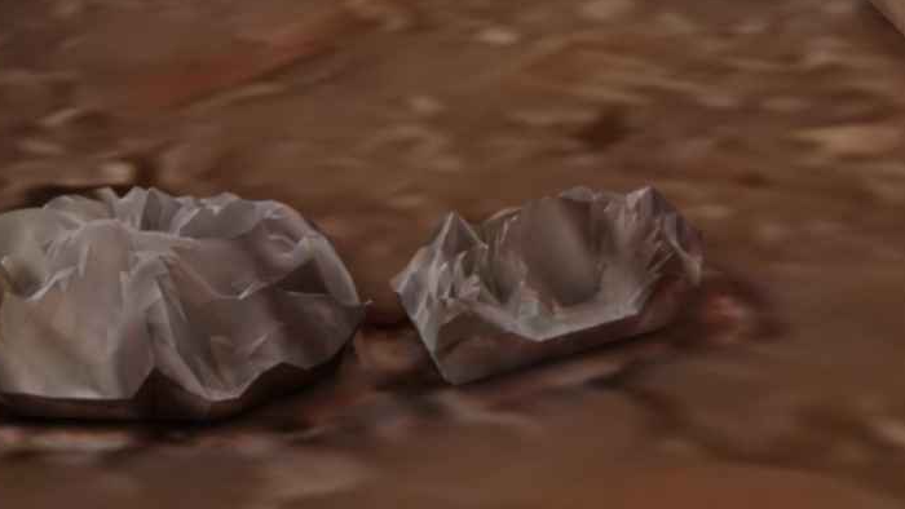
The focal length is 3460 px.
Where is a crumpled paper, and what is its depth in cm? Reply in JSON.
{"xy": [123, 333], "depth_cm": 37.6}
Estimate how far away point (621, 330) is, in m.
0.39
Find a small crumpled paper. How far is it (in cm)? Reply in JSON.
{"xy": [526, 278], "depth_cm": 38.5}
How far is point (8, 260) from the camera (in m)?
0.39
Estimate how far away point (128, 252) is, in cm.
38.2
